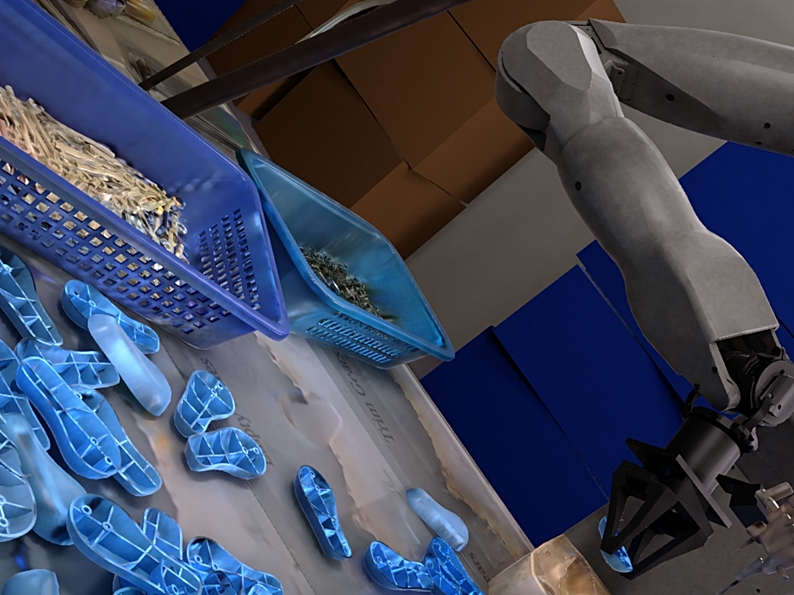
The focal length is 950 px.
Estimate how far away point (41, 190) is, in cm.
63.5
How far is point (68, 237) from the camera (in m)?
0.591
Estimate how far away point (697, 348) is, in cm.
91.0
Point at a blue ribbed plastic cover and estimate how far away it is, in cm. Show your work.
Location: (53, 393)
Endpoints: (31, 356), (107, 476)
Span in the image = sqrt((107 - 31)**2 + (476 - 356)**2) = 142 px
Physical span ~ 7.4 cm
Depth = focal length * physical span / span in the image = 950 * 7.4 / 142 = 49.5 cm
